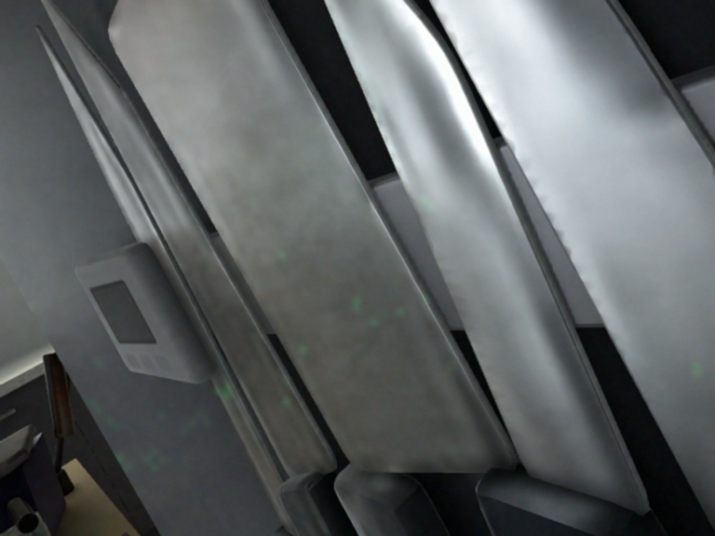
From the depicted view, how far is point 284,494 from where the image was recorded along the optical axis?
24.5 cm

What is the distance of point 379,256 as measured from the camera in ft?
0.488

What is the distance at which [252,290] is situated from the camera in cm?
20.3

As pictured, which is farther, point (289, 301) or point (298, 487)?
point (298, 487)

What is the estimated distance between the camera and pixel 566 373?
12.3cm

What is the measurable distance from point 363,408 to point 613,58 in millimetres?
128

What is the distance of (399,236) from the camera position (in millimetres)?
143

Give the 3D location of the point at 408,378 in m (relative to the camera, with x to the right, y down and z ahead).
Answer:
(0.014, 0.030, 0.163)

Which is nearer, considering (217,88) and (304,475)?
(217,88)

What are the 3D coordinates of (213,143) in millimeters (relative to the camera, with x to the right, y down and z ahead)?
(-43, -37, 179)

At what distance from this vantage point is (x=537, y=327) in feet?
0.404

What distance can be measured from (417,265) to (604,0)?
7.1 centimetres

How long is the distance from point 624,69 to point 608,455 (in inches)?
3.09

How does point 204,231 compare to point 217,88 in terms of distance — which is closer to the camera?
point 217,88

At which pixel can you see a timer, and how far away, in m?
(126, 310), 0.277 m

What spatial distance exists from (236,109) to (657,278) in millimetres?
114

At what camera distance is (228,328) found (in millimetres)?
231

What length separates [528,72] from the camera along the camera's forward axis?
0.100 meters
